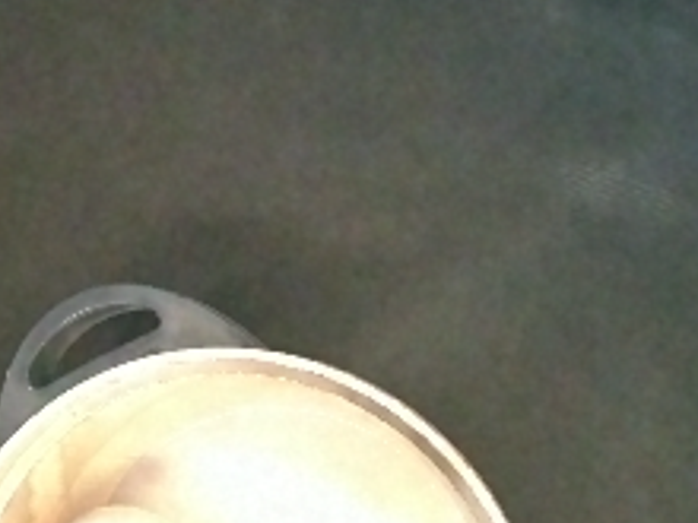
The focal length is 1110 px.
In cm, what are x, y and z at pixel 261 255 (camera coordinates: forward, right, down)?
(26.3, -2.1, -0.1)

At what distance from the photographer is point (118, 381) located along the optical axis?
8.36 inches

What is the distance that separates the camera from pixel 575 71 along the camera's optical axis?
258 mm

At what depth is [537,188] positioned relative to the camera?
0.26 m

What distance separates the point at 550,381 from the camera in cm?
25.2

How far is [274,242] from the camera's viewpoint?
0.864ft

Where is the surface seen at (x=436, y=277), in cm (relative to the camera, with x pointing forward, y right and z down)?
(25.7, 2.0, 0.4)

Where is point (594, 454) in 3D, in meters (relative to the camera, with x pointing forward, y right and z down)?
(0.249, 0.054, 0.043)

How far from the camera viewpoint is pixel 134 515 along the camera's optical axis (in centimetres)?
23.4

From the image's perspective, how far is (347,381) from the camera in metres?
0.20

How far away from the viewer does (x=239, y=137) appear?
0.27m

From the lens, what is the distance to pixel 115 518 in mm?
231
